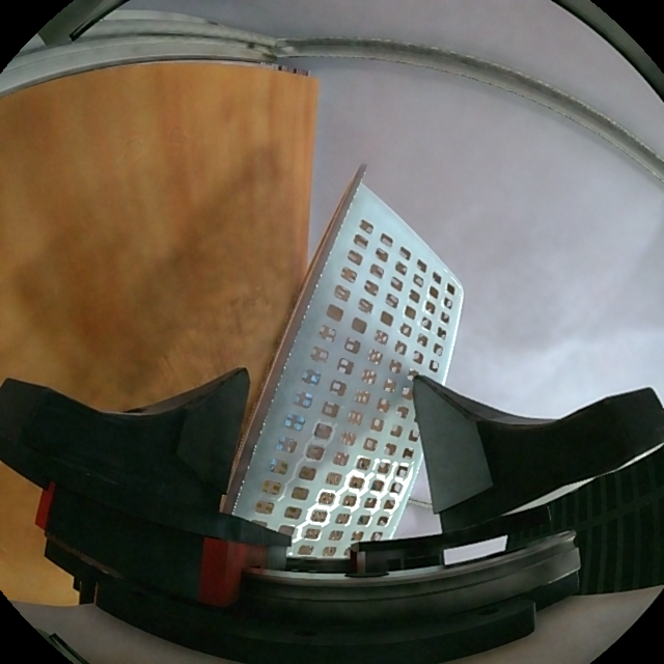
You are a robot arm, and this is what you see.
How much extra depth does pixel (564, 383) have over pixel (231, 448)?

Around 27.8 centimeters deeper.

How far are pixel (312, 307) and pixel (471, 371) from each other?

Straight line: 42.4 centimeters.

How far away from the viewer does pixel (312, 307) sit?

Estimated at 12.8 centimeters.

As seen in the photo, which lies farther from the camera: pixel (161, 68) or pixel (471, 371)?

That would be pixel (471, 371).

what is distance of pixel (497, 310) to the camera

It's roughly 36.5 centimeters from the lens.

Say whether pixel (390, 419) is located less than 20 centimeters from the camera that shot this. Return a boolean.

True

